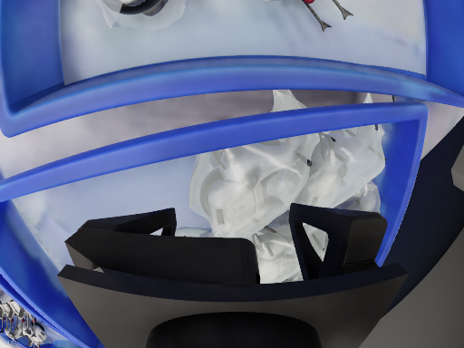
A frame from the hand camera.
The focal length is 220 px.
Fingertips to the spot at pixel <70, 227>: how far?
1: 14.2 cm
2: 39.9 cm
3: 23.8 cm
3: 23.8 cm
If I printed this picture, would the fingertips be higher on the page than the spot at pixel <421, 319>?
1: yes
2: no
1: yes
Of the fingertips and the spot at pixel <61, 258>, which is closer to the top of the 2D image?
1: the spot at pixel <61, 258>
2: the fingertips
2: the fingertips
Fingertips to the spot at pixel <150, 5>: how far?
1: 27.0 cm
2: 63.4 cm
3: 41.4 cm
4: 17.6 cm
4: 17.6 cm
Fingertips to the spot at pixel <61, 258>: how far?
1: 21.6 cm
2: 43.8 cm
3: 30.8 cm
3: 30.8 cm
